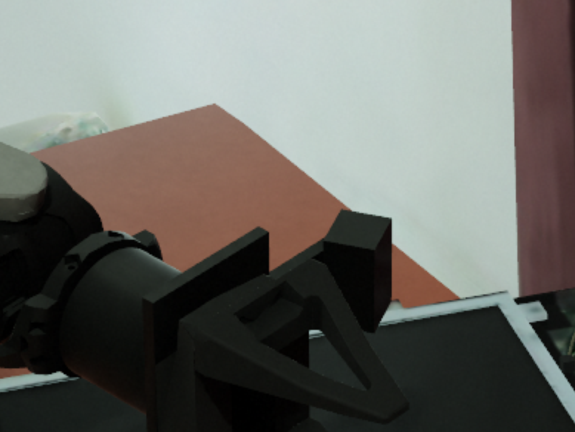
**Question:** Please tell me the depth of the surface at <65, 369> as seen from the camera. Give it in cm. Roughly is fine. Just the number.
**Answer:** 142

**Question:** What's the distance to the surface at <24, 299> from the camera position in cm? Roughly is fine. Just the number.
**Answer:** 143

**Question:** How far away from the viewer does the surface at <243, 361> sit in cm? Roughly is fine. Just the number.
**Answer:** 132

